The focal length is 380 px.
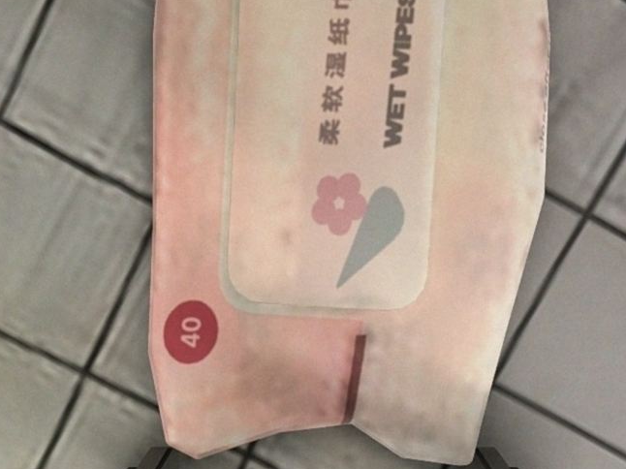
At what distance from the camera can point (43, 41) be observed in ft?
0.364

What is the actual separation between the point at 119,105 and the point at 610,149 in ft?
0.476

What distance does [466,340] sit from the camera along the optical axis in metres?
0.094

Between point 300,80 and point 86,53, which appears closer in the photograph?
point 300,80

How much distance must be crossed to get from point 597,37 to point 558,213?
0.052 metres

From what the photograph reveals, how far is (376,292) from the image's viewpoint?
0.299 feet

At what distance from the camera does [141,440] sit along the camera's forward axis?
0.396 feet

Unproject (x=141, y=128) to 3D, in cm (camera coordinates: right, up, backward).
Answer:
(-5.0, 3.1, -11.3)

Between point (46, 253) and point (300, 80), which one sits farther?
point (46, 253)

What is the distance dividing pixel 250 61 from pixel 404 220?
5.1 centimetres

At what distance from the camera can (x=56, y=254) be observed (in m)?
0.116

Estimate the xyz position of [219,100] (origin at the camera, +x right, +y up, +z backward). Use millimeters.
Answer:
(-22, 32, -90)

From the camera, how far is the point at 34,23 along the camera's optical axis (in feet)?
0.362

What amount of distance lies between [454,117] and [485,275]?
3.8 cm

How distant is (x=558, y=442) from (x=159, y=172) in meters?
0.142

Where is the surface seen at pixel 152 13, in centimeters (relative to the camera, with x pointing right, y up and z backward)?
(-4.6, 6.4, -11.0)

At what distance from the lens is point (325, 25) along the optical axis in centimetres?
8.6

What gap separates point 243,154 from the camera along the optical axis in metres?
0.089

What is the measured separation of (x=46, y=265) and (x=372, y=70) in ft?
0.359

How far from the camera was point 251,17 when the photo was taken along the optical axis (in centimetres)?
8.6

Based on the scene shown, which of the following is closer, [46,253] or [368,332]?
[368,332]
